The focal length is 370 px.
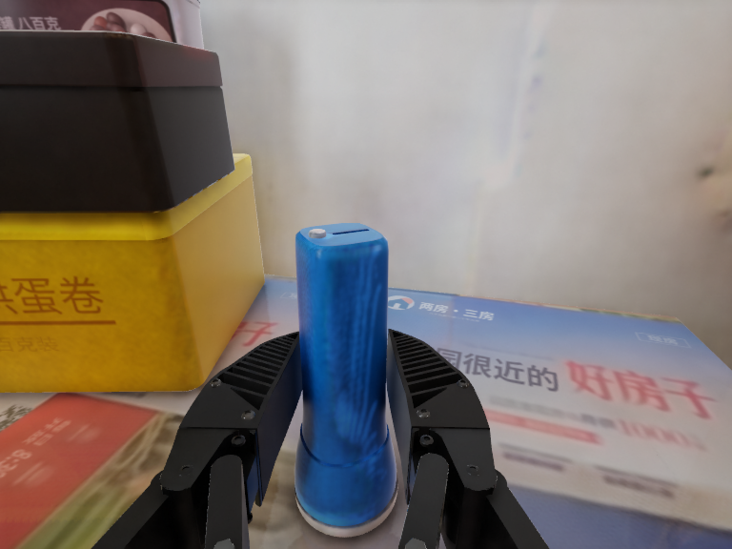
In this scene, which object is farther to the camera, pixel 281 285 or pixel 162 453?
pixel 281 285

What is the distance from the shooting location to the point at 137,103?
0.160 metres

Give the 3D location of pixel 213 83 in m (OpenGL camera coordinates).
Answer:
(-0.095, 0.119, -0.229)

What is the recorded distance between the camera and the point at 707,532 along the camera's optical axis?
156mm

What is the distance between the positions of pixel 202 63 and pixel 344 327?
18.9 centimetres

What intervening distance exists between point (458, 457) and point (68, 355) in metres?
0.243

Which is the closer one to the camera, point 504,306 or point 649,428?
point 649,428

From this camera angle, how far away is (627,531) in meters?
0.156

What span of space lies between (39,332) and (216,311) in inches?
3.86

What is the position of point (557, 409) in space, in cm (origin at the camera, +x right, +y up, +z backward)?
(11.6, -8.2, -22.2)

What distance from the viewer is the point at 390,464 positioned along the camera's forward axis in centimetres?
15.7

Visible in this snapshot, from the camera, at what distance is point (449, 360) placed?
0.267 meters

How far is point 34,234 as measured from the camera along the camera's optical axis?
194 millimetres

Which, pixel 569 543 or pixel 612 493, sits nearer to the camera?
pixel 569 543

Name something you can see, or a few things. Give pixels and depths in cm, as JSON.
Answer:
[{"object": "small blue flashlight", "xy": [352, 504], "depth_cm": 14.7}, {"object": "black box", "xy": [124, 139], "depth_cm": 16.4}, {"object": "yellow box", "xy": [60, 292], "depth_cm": 20.7}]

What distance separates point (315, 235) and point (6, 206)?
6.60 inches

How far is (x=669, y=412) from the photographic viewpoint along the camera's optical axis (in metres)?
0.220

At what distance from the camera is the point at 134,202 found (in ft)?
0.580
